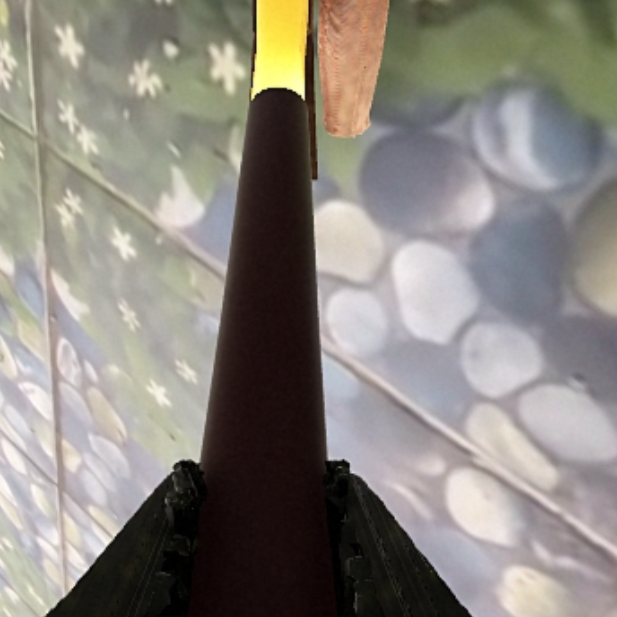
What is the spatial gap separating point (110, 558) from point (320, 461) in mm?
30

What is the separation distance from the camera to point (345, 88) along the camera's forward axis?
0.953 feet

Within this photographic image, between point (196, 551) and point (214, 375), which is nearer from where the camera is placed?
point (196, 551)

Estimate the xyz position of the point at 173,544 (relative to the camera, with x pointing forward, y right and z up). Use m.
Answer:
(0.073, -0.012, -0.022)

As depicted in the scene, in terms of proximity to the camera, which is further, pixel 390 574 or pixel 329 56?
pixel 329 56

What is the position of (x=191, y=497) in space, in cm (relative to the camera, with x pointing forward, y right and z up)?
(7.9, -1.2, -1.9)

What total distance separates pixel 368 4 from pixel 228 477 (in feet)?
0.725

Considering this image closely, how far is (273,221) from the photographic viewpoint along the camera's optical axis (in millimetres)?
130

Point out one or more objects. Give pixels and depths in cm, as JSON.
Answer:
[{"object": "chisel", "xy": [348, 61], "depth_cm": 28.3}]

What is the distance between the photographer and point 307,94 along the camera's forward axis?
0.977 feet

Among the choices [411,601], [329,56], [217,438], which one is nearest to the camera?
[411,601]

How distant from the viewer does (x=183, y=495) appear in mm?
77

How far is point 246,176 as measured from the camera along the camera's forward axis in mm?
145

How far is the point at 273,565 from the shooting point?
7.8cm

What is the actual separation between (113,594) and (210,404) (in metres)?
0.039

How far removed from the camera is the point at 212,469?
0.293 feet

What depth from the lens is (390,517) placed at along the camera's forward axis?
8.1 centimetres
